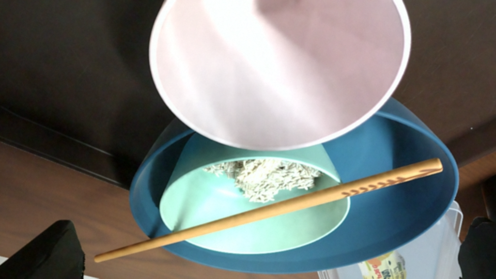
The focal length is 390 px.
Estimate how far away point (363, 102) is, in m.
0.133
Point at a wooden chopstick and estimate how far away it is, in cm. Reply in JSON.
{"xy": [379, 180], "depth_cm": 20.9}
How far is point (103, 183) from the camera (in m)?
0.319
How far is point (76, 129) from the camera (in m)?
0.260
